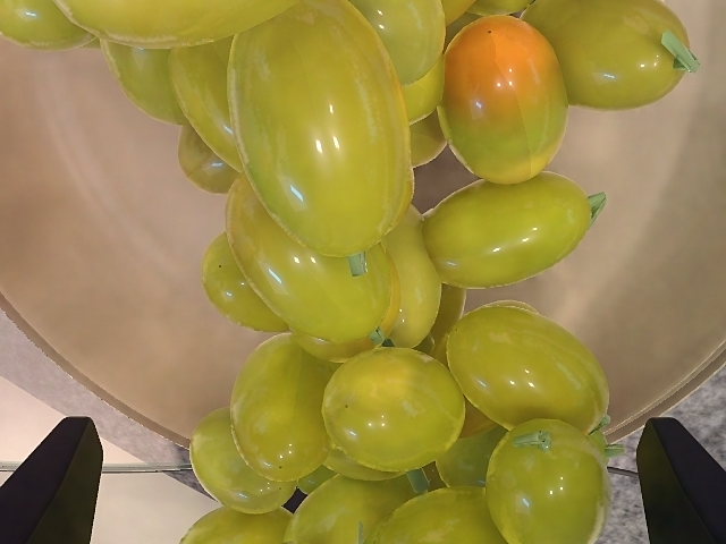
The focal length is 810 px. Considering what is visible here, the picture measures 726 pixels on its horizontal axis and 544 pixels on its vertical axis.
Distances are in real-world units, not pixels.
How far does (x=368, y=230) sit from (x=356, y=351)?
46 millimetres

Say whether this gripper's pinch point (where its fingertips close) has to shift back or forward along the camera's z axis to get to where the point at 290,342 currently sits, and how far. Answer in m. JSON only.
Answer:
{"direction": "forward", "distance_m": 0.025}

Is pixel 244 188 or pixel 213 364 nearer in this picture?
pixel 244 188

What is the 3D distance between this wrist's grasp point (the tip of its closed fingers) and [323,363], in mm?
26

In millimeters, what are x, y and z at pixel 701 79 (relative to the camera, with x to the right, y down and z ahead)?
(70, -40, 169)

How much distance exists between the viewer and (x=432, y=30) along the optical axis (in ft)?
0.34

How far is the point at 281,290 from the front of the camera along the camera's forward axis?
0.383 ft

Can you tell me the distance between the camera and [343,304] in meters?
0.12

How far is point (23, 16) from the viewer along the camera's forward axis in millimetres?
95

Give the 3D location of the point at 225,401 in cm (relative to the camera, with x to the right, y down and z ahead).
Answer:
(-3.6, 3.4, 21.1)

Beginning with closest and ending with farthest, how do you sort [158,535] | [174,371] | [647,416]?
1. [647,416]
2. [174,371]
3. [158,535]

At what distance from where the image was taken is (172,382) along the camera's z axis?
0.21 m

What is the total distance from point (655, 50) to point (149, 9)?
0.08m

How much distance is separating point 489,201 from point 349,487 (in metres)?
0.07

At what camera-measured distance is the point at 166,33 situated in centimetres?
6.7

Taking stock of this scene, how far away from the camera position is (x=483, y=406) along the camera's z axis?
0.14 m

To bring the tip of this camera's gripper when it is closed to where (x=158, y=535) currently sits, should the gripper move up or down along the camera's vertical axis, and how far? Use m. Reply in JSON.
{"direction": "down", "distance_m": 0.259}

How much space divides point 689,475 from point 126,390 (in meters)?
0.14

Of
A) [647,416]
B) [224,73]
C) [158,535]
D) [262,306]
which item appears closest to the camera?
[224,73]

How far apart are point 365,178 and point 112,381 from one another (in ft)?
0.44

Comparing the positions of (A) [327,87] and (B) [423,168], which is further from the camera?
(B) [423,168]

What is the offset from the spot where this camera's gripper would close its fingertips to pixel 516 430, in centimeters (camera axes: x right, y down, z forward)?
(2.3, -0.1, -0.1)

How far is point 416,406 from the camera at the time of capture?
4.87 inches

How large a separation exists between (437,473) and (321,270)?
0.258 ft

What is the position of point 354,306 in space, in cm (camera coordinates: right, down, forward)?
(-0.1, 0.5, 11.9)

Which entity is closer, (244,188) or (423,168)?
(244,188)

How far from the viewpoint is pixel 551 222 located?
142 millimetres
